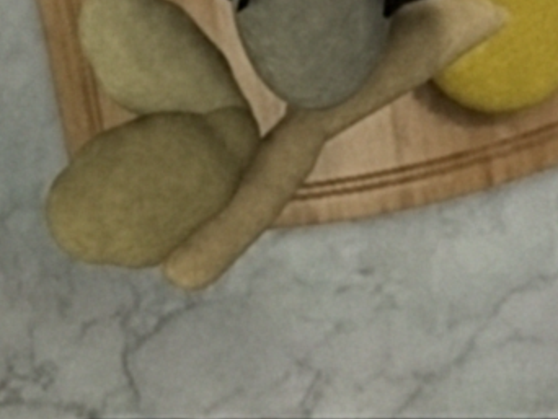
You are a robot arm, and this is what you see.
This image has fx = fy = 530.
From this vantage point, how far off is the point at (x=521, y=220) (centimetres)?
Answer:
31.7
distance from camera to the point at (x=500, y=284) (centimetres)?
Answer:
31.7
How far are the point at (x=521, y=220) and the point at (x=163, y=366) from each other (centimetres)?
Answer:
21.4
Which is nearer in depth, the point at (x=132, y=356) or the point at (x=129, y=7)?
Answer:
point at (x=129, y=7)
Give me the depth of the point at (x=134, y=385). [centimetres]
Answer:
29.2
